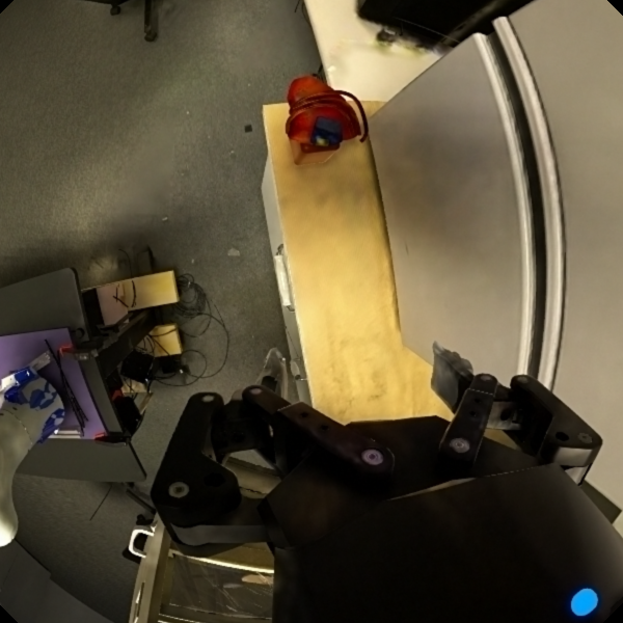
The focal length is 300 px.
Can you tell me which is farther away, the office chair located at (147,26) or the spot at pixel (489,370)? the office chair located at (147,26)
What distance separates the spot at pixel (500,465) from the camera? roughly 6.4 cm
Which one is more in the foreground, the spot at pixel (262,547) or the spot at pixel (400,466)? the spot at pixel (400,466)
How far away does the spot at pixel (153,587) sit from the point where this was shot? roughly 14.8 cm
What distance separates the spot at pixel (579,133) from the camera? roughly 11.0 cm
